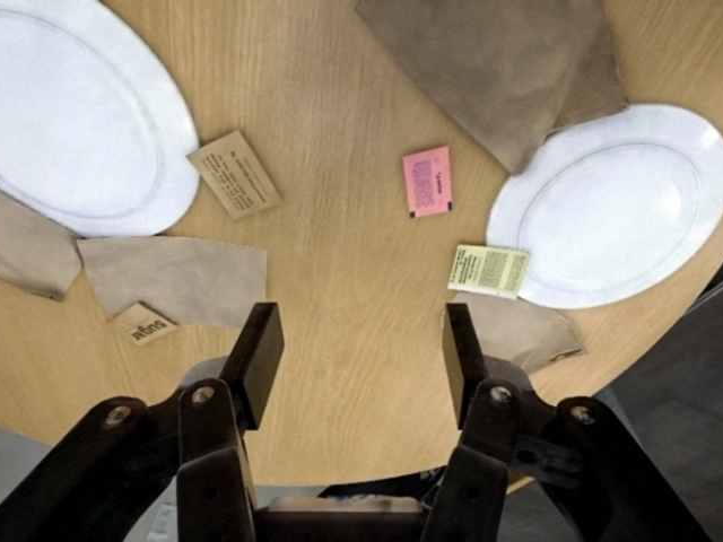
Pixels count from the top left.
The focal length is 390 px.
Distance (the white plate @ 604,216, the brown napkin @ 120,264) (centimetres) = 41.3
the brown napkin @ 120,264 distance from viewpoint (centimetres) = 35.7
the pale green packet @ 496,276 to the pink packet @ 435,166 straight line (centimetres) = 11.8
